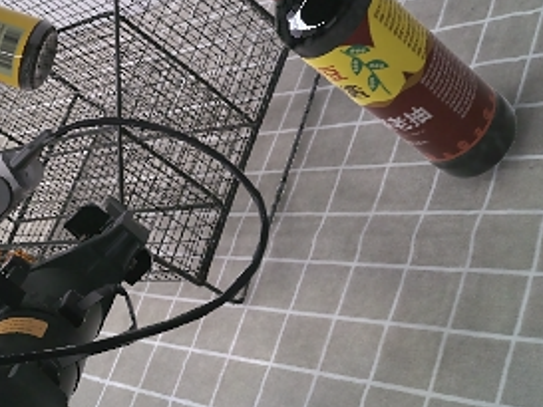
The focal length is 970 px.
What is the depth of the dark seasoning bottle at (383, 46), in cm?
56.4
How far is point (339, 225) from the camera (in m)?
0.700
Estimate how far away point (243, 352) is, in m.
0.703
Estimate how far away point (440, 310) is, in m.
0.590
